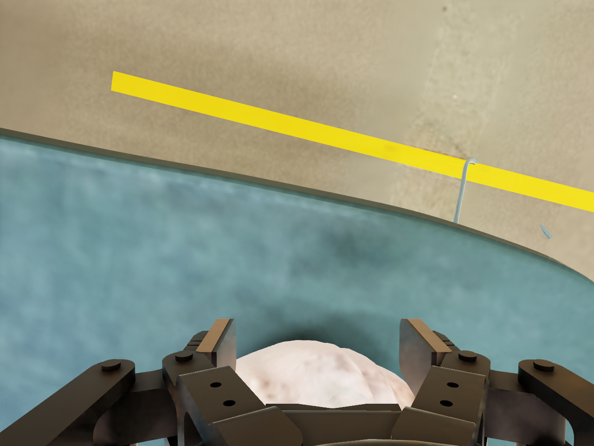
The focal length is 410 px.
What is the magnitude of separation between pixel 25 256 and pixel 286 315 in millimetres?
150

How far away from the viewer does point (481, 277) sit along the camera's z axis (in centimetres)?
23.5

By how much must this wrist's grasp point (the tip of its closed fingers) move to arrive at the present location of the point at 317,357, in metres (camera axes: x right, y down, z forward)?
(0.001, 0.013, 0.023)

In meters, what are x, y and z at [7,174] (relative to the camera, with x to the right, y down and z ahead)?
(-0.154, -0.026, 0.220)

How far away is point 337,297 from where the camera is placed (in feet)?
0.781

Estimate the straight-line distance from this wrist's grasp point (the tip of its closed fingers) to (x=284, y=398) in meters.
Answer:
0.038

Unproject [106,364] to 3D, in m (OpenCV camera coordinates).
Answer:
(-0.051, 0.038, 0.111)

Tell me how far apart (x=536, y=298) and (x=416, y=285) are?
7.0cm

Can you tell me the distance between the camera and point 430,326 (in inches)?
9.57

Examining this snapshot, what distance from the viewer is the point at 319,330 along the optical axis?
243 mm

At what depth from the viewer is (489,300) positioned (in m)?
0.239

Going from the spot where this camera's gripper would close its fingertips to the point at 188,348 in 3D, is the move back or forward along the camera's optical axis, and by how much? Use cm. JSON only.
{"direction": "back", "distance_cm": 2.3}

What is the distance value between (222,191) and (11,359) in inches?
6.51

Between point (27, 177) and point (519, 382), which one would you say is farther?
point (27, 177)

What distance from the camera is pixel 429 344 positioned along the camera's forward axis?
0.432ft

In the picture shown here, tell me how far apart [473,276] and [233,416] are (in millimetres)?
193

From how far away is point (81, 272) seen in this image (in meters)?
0.234

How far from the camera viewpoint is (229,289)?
237mm

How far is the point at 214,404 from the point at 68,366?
21.1 cm

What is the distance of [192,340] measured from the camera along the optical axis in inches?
5.77

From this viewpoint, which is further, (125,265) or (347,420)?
(125,265)

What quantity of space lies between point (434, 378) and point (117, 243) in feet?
0.622

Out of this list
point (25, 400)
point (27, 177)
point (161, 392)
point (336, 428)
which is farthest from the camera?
point (25, 400)

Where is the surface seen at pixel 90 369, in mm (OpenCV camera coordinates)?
(-55, 39, 111)

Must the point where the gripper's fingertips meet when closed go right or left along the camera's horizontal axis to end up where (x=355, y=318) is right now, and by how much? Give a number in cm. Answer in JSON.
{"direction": "right", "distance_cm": 2.6}

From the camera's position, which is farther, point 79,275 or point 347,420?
point 79,275

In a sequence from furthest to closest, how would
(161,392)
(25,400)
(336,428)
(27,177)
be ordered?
1. (25,400)
2. (27,177)
3. (161,392)
4. (336,428)
